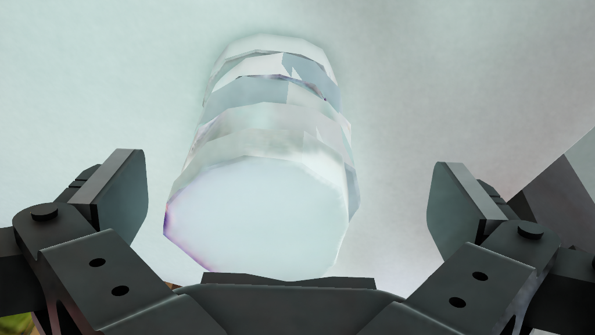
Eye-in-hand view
<question>Which lies at a shorter distance from the camera: the spot at pixel (x=119, y=12) or the spot at pixel (x=71, y=311)?</question>
<answer>The spot at pixel (x=71, y=311)</answer>
<question>Guess how far the spot at pixel (x=156, y=21) is from the lens.</question>
<answer>28.1 centimetres</answer>
<question>Say the depth of the pale faceted cylinder at (x=314, y=78).</question>
<answer>25.1 centimetres</answer>
<question>Which lies at a shorter distance from the camera: the spot at pixel (x=336, y=324) or the spot at pixel (x=35, y=18)?</question>
<answer>The spot at pixel (x=336, y=324)</answer>
<question>distance the pale faceted cylinder at (x=314, y=78) and the spot at pixel (x=119, y=12)</question>
<answer>12.0 centimetres</answer>
<question>If you stretched a string from the spot at pixel (x=475, y=21) straight to the spot at pixel (x=35, y=18), how long would it be?</question>
<answer>24.9 centimetres</answer>
<question>How far away from the viewer does the spot at pixel (x=475, y=21) sit?</question>
<answer>27.3 centimetres</answer>
<question>Depth estimate for the spot at pixel (x=404, y=15), please.</question>
<answer>27.3 centimetres</answer>
